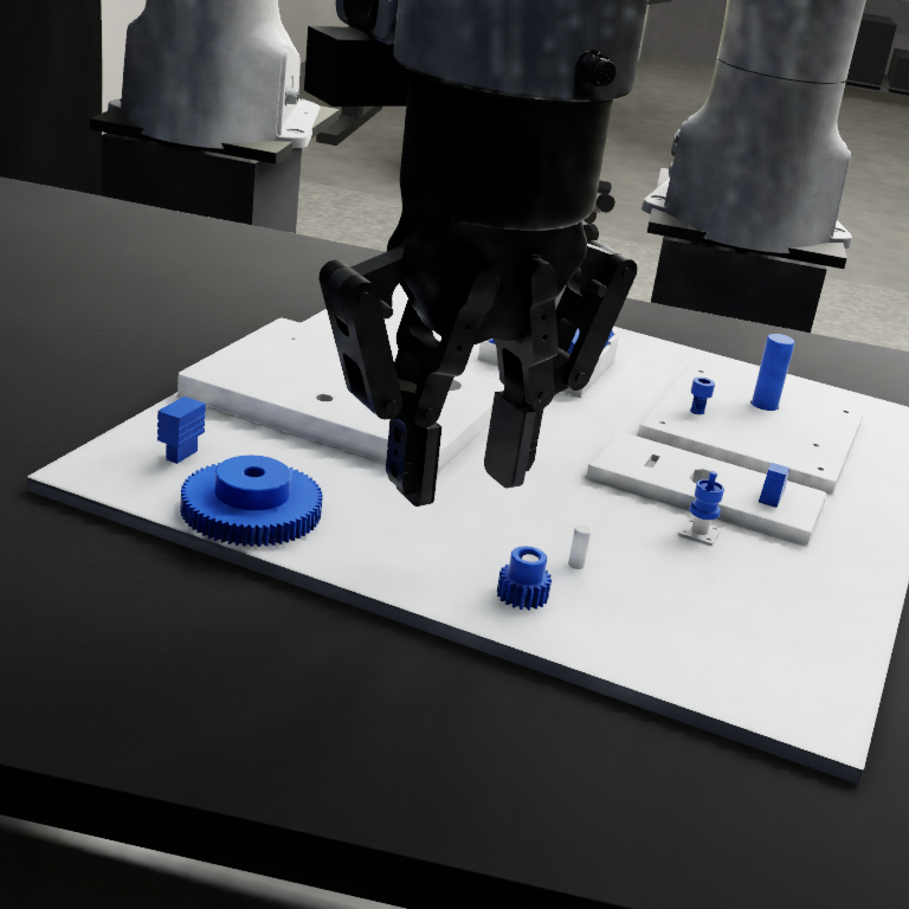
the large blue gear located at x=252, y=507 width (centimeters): 6.2
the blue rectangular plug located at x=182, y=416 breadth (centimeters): 2.4
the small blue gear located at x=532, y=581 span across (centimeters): 2.3
